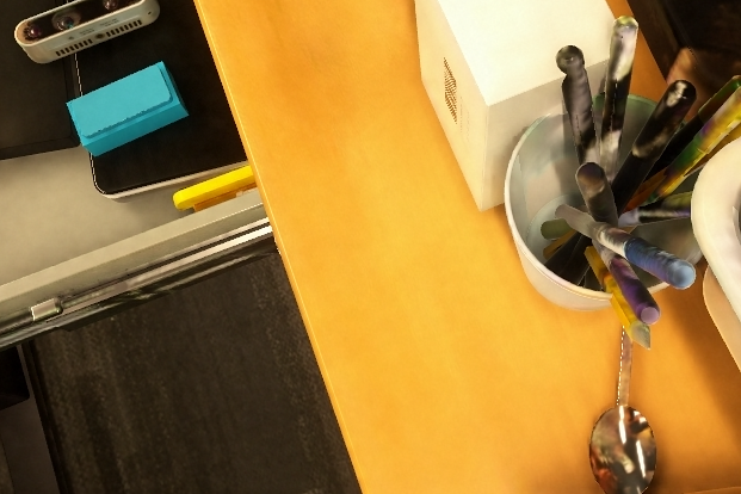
### Quick check: width of the blue block located at column 158, row 92 (centimetres)?
3.7 cm

### longest dimension the blue block located at column 158, row 92
(Unit: centimetres)
6.5 cm

### How far from the pen located at column 627, row 44 is the metal utensil located at column 616, row 428 (centimetres)?
17.6 cm

